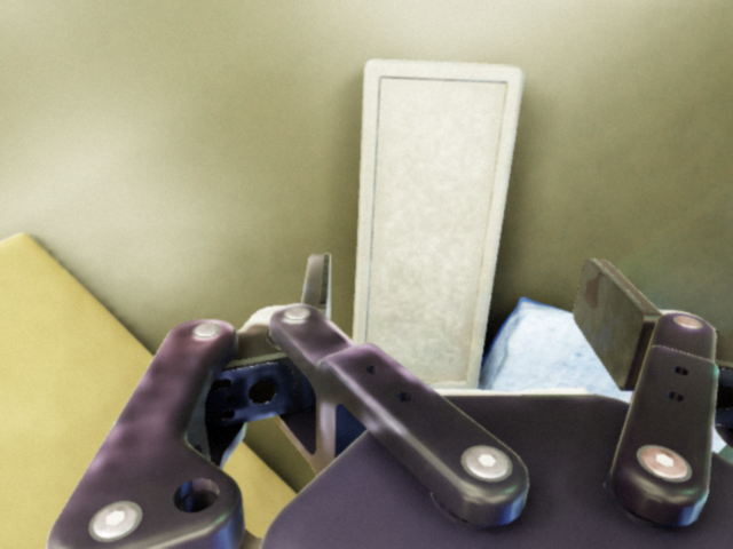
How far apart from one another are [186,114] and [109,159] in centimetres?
3.7

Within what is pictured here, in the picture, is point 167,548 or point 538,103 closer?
point 167,548

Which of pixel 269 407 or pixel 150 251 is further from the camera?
pixel 150 251

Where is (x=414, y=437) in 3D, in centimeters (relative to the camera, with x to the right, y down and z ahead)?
(0.7, 2.4, 8.0)

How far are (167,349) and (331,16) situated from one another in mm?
144

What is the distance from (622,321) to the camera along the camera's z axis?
13.9cm

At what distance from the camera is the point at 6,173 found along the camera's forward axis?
220mm

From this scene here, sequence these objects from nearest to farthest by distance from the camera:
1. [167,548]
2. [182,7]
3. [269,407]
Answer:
1. [167,548]
2. [269,407]
3. [182,7]

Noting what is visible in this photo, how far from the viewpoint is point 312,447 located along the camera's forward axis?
115 mm

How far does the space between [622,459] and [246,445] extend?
0.22 m

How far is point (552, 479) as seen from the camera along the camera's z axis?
0.08 meters

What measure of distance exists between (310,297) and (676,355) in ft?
0.26

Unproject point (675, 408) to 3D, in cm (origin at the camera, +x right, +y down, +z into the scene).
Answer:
(4.9, 2.2, 8.7)

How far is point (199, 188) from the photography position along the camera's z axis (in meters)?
0.22

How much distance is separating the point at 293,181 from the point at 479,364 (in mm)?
105

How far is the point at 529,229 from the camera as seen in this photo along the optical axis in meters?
0.23

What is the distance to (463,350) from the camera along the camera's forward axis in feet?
0.71

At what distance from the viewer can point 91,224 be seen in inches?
8.95

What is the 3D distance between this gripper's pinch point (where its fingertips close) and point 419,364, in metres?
0.06

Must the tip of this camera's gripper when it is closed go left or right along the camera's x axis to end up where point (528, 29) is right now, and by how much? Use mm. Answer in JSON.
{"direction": "right", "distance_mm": 32}

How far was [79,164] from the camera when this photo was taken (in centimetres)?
21.8

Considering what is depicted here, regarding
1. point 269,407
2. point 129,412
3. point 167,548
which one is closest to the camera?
point 167,548

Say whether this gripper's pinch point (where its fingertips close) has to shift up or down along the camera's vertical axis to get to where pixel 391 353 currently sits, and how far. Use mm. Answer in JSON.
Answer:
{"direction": "down", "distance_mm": 33}

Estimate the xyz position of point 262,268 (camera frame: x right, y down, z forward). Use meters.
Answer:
(-0.045, -0.003, 0.234)

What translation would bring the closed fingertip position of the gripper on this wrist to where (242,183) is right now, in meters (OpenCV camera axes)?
(-0.078, -0.036, 0.046)

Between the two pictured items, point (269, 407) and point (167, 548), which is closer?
point (167, 548)

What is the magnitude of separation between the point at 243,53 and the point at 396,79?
0.208 ft
